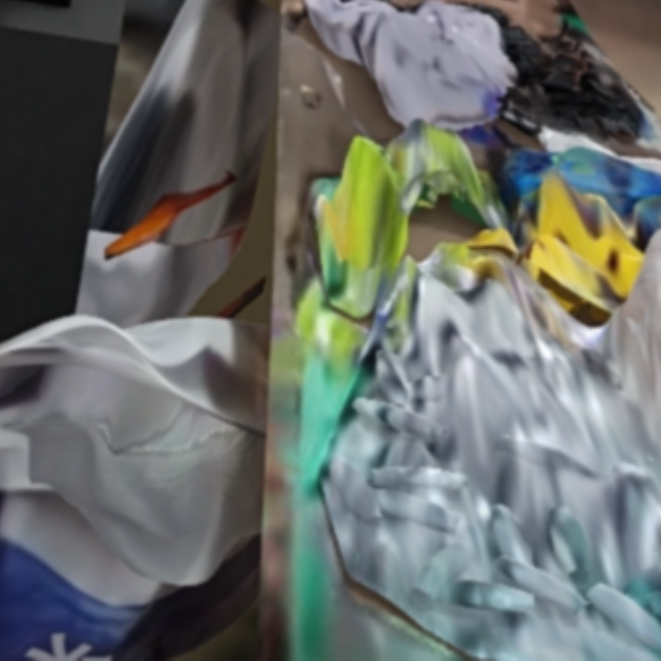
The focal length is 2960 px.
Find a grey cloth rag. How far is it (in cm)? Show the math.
Location: (438, 70)
Edge pixels: (326, 46), (516, 81)
Span in pixels = √((516 - 326)² + (81 - 46)²) = 193 px
Physical span ≈ 13.9 cm
Depth = focal length · physical span / span in pixels = 2960 · 13.9 / 193 = 213.2 cm
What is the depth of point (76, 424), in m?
1.823
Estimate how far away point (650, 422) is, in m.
1.785
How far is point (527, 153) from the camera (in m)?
2.023
